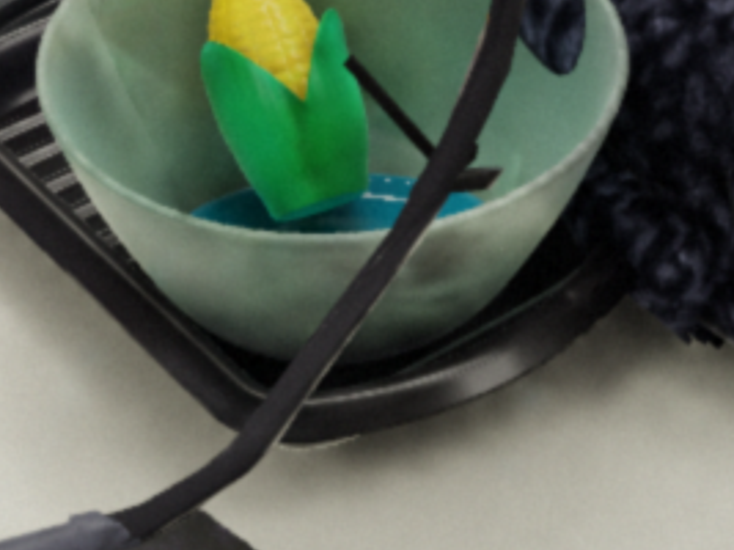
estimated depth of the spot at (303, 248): 55.7 cm
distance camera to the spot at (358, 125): 65.6 cm
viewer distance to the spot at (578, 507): 60.5 cm
